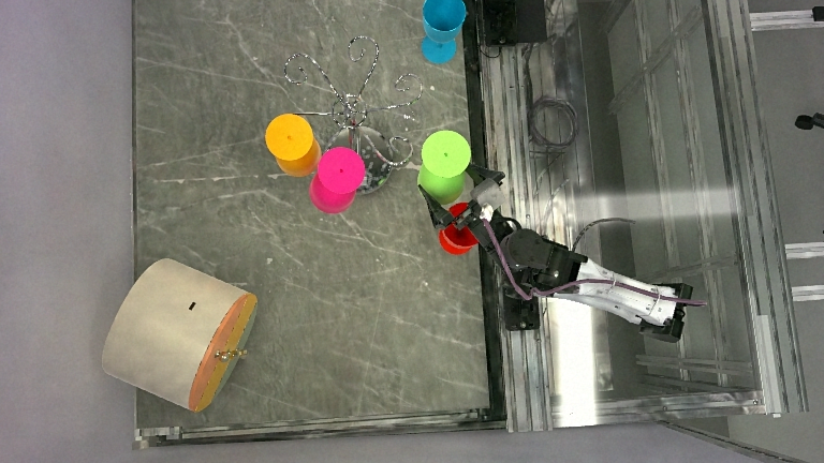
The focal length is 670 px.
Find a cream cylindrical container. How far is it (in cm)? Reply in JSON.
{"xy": [171, 353], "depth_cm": 110.7}
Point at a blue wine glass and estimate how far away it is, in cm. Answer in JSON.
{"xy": [439, 49], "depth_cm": 145.5}
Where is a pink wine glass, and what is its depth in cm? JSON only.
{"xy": [341, 191], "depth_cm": 106.7}
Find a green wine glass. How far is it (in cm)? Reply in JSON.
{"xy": [438, 161], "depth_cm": 103.0}
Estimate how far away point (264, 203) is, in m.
1.404
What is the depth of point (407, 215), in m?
1.407
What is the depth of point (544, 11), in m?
1.471
